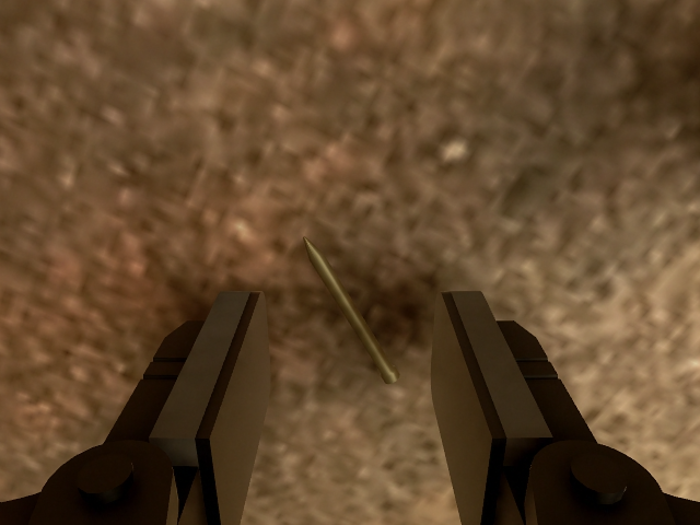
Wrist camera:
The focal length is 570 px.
Q: Is the closest approach of the TCP's axis to the surface at (236, 103) within 29mm? Write 1 for yes and 0 for no.
A: 0
Q: Estimate the straight-line distance from the gripper tips to the metal nail at (364, 333). (Unit: millimetres) Number only.
A: 12
Q: I need the offset from my fingertips to the surface at (363, 302) along my own left/right, up/down and forward/back axes. (Unit: millimetres) Number only. Use signs: + is left and up and forward.
A: (-2, 2, 15)
